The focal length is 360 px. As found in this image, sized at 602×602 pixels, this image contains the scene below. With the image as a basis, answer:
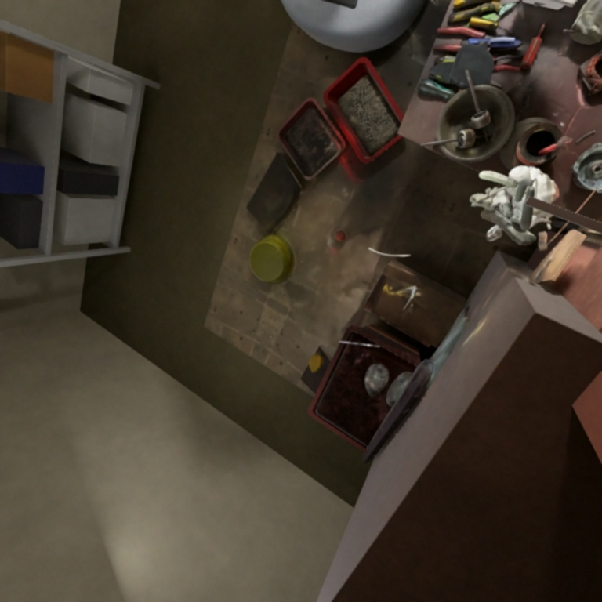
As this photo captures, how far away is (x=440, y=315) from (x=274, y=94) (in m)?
1.296

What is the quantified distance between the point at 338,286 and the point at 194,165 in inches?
42.29

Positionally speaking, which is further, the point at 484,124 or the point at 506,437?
the point at 484,124

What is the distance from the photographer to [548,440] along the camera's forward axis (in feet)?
1.966

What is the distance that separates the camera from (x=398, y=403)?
1303mm

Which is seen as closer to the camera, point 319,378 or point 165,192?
point 319,378

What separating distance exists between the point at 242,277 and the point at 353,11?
4.244 feet

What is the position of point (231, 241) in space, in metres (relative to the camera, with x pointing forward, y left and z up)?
(2.030, 0.393, 0.335)

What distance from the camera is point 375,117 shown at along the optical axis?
1.514m

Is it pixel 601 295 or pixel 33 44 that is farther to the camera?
pixel 33 44

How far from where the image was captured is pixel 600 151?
84.7 centimetres

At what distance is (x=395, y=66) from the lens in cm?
149.1

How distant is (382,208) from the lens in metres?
1.639

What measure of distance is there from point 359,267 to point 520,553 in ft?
4.130

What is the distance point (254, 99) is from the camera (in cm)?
178.7

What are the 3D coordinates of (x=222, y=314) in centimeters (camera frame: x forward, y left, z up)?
(217.6, 47.8, -8.3)

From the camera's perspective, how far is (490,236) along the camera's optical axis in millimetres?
1016

